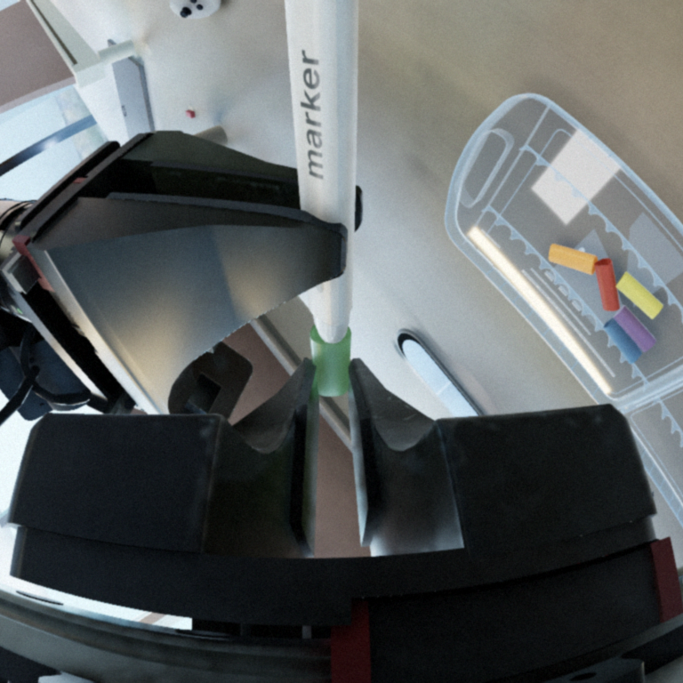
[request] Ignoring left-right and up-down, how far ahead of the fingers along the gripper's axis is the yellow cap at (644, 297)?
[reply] 53 mm
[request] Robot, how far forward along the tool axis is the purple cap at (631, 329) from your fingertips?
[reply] 49 mm
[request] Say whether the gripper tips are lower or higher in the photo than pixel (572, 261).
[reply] lower
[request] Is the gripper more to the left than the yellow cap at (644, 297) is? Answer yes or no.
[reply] yes
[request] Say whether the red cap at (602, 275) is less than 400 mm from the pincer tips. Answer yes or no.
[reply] yes
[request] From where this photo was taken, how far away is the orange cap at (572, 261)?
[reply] 225 mm
